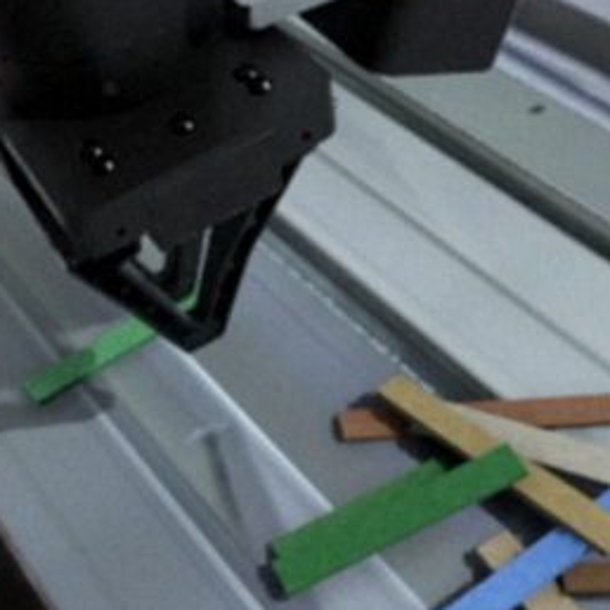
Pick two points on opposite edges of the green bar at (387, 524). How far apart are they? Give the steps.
Real size ≈ 7.7 cm
Edges: (279, 579), (519, 459)
Size in the image = √((519 − 279)² + (579 − 459)²) = 268 px
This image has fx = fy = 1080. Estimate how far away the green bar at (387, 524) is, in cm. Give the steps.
Distance = focal length × real size / size in the image = 1080 × 7.7 / 268 = 31.0 cm
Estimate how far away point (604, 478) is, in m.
0.310
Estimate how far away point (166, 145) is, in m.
0.225
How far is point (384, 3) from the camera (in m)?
0.251
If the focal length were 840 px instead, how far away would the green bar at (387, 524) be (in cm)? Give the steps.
Distance = focal length × real size / size in the image = 840 × 7.7 / 268 = 24.1 cm
